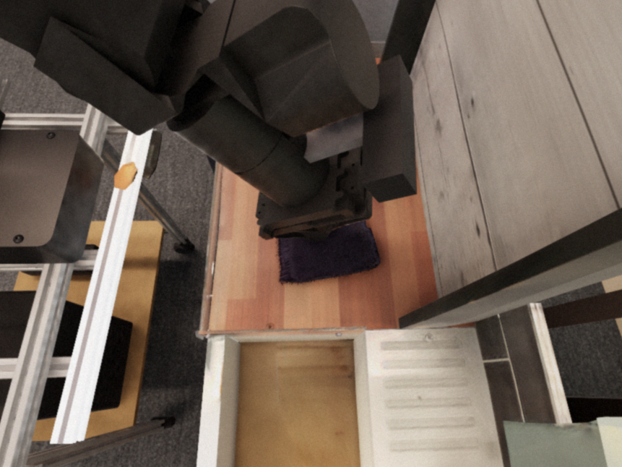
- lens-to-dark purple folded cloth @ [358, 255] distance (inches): 14.5
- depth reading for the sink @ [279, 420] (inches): 15.8
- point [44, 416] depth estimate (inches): 17.6
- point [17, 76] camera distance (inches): 46.0
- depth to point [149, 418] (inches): 30.3
